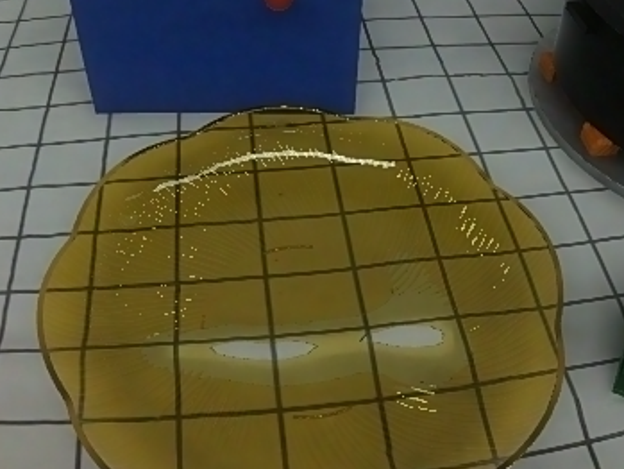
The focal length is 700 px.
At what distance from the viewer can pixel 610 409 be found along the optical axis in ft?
1.04

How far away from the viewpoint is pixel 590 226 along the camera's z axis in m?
0.40

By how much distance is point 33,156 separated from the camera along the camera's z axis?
1.405ft

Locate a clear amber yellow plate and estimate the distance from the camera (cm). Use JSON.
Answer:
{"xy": [274, 226], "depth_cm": 38.9}

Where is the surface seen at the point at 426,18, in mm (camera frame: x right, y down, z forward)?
(92, -171, 535)

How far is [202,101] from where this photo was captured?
0.45 metres

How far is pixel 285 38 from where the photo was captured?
41.0 centimetres

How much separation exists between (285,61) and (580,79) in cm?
19.0

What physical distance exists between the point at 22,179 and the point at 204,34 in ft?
0.48

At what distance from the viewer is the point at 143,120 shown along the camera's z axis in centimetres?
44.9

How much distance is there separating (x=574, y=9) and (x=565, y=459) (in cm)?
26.4

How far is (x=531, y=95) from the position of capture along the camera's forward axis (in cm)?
47.0

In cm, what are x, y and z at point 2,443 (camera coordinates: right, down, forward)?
(-14.7, 10.3, 30.3)

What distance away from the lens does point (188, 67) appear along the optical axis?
426 millimetres
